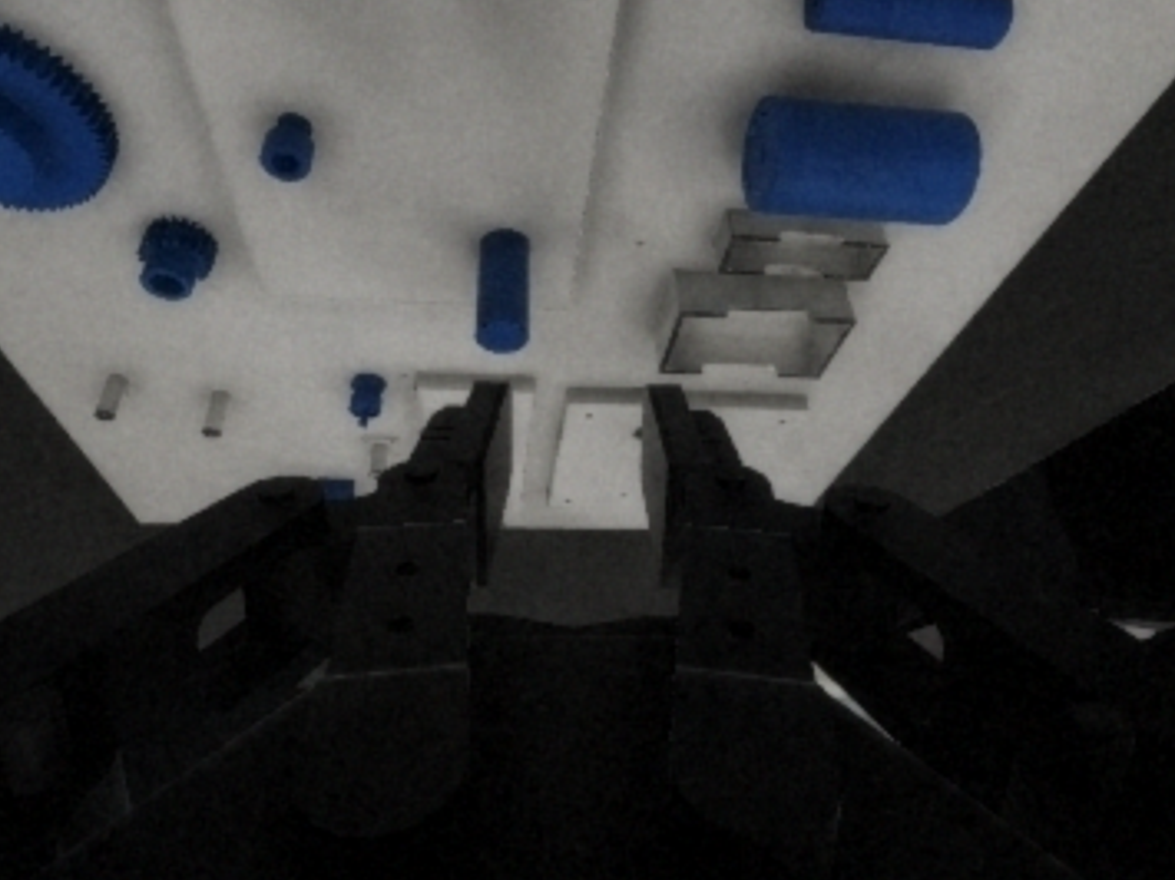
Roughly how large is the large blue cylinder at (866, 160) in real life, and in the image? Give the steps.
Actual size ≈ 6.5 cm
Opposite edges: (742, 152), (978, 169)
Size in pixels = √((978 − 742)² + (169 − 152)²) = 237 px
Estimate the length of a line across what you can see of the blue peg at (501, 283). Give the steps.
Actual size ≈ 4.0 cm
Opposite edges: (501, 228), (501, 353)
Size in pixels = 353 − 228 = 125 px
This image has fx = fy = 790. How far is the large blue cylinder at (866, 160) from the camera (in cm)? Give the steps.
Distance = focal length × actual size / size in pixels = 790 × 6.5 / 237 = 21.7 cm
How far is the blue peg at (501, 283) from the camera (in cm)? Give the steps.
Distance = focal length × actual size / size in pixels = 790 × 4.0 / 125 = 25.3 cm
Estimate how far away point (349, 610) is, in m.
0.076
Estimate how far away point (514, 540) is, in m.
0.510
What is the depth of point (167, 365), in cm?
32.6
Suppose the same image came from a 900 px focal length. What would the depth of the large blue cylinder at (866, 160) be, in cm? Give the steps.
Distance = focal length × actual size / size in pixels = 900 × 6.5 / 237 = 24.7 cm
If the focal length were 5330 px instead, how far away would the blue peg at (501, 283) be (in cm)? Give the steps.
Distance = focal length × actual size / size in pixels = 5330 × 4.0 / 125 = 170.6 cm
